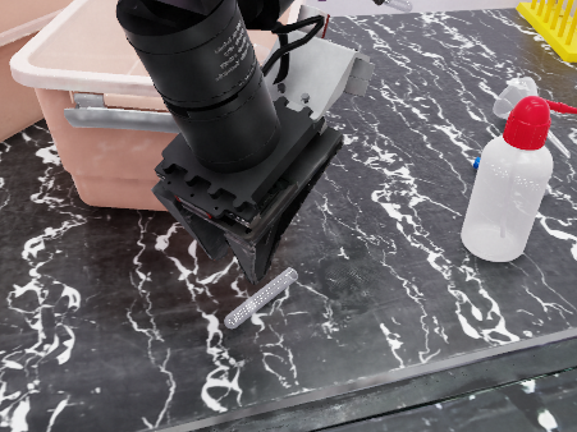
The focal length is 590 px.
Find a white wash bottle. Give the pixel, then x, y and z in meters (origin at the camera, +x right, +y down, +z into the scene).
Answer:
[505,196], at (0.180, -0.017, 0.478)

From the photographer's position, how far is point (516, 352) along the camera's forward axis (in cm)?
45.6

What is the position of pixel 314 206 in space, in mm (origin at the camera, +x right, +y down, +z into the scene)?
(26, -9, 586)

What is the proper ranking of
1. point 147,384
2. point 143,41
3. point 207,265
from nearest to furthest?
point 143,41, point 147,384, point 207,265

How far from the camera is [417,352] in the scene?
0.444m

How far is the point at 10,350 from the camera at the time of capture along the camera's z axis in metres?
0.444

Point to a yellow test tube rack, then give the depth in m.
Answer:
(544, 19), 0.982 m

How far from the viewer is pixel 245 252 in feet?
1.212

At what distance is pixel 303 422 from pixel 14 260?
284 mm

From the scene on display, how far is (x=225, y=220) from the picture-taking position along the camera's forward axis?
1.202 feet

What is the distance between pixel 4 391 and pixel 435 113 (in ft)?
1.839

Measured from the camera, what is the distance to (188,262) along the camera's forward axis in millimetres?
519

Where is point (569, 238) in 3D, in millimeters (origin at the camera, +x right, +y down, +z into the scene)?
(273, 22, 553)

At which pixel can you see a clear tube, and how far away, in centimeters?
(250, 307), 46.3 centimeters

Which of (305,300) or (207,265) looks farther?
(207,265)

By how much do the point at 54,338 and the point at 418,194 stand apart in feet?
1.182

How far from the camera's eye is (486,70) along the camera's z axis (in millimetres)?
853

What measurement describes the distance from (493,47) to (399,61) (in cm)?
17.6

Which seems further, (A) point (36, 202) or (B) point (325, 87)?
(A) point (36, 202)

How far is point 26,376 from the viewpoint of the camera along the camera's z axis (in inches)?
16.78
